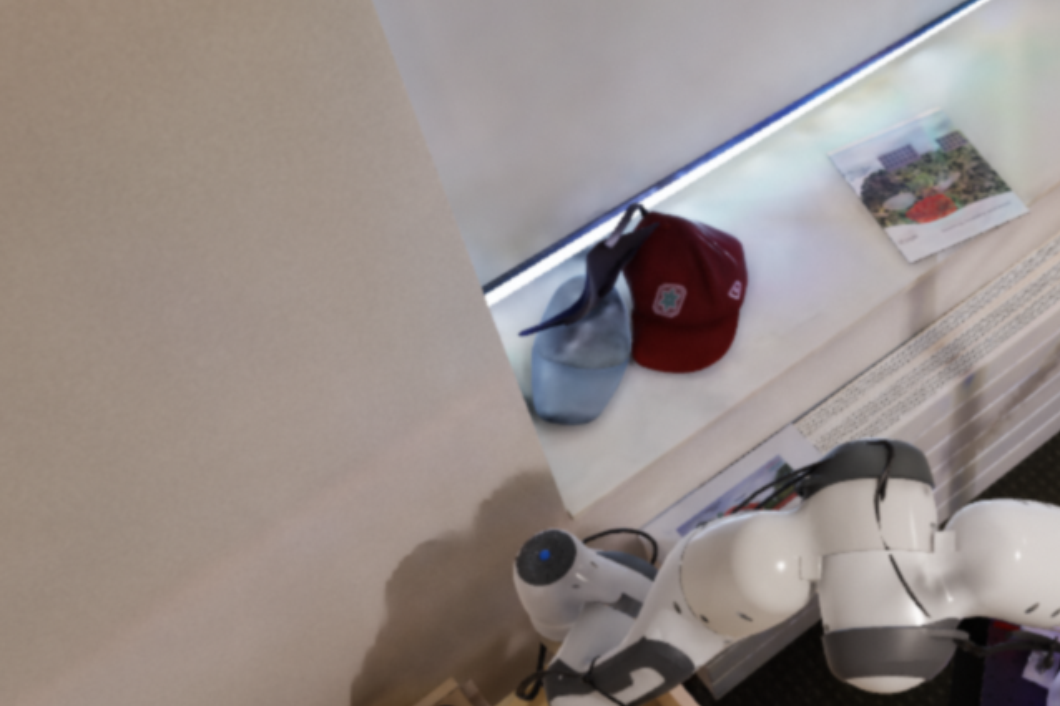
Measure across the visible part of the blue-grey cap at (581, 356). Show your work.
True size: about 14.9 cm
Edge pixels: (531, 356), (629, 356)
Apparent size = 629 - 531 = 98 px
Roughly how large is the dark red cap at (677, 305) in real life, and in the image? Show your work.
True size: about 24.6 cm
Edge pixels: (661, 371), (699, 221)
Apparent size = sqrt((699 - 661)^2 + (371 - 221)^2) = 155 px
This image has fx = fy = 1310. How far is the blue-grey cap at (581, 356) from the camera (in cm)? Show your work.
Depth = focal length * true size / apparent size = 1310 * 14.9 / 98 = 199.2 cm
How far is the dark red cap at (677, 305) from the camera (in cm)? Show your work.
Depth = focal length * true size / apparent size = 1310 * 24.6 / 155 = 207.9 cm
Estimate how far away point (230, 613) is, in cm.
153.9
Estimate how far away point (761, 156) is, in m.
2.240
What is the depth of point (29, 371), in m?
1.164
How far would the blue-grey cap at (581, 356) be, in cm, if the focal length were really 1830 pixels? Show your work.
Depth = focal length * true size / apparent size = 1830 * 14.9 / 98 = 278.2 cm
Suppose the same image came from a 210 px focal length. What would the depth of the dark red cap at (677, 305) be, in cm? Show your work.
Depth = focal length * true size / apparent size = 210 * 24.6 / 155 = 33.3 cm
